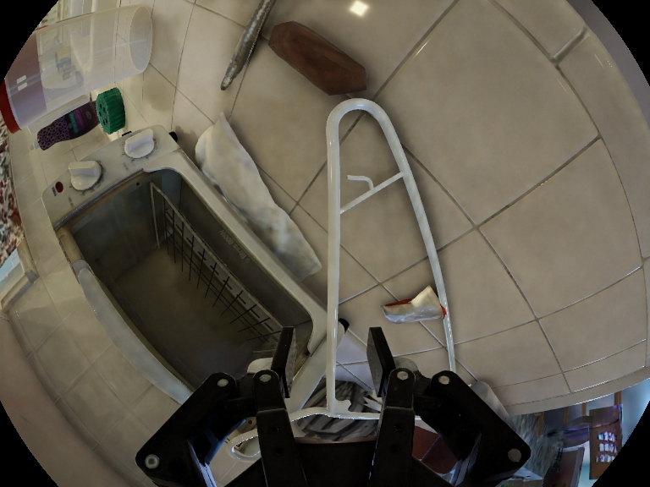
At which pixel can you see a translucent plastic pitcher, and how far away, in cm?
(114, 57), 16.5 cm

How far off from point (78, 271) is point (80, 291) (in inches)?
13.44

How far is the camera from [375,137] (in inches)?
6.13

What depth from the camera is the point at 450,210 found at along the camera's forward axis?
0.512 ft

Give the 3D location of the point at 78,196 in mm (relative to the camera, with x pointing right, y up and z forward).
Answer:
(-255, 49, 163)

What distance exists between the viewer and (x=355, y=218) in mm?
207

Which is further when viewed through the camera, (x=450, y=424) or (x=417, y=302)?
(x=417, y=302)

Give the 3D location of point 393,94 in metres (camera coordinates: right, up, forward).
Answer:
(0.043, 0.093, 0.131)

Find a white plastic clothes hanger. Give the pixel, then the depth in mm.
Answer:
(333, 408), 179 mm

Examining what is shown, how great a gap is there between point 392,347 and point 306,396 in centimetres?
13.0

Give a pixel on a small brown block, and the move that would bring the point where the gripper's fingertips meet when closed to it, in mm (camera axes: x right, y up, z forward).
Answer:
(328,62), offset (-2, 157, -30)

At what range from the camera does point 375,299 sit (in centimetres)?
25.3

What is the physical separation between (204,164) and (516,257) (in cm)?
31.8

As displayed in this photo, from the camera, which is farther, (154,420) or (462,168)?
(154,420)

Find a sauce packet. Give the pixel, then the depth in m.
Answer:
(401, 309), 0.229 m

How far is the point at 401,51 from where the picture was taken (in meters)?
0.111

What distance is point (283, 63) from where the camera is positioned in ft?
0.502

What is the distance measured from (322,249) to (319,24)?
0.202 metres

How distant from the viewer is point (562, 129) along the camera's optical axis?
0.083 metres

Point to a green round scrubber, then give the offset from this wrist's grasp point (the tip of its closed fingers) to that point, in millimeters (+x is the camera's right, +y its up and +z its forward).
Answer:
(112,107), offset (-424, 325, 167)

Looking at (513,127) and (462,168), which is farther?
(462,168)

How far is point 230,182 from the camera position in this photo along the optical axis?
0.247 meters
